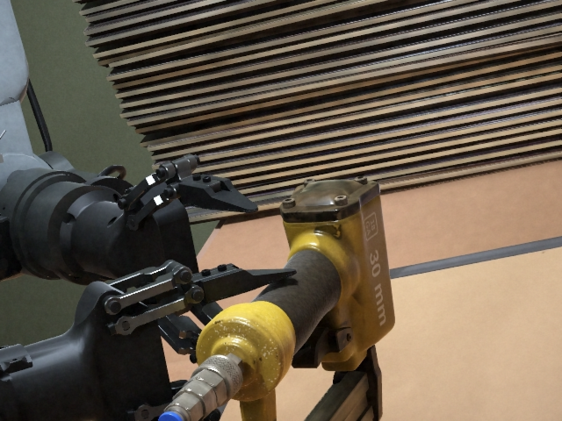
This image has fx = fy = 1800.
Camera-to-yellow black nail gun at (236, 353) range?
about 96 centimetres
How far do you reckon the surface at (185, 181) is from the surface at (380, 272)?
about 13 centimetres
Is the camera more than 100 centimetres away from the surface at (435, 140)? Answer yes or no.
yes
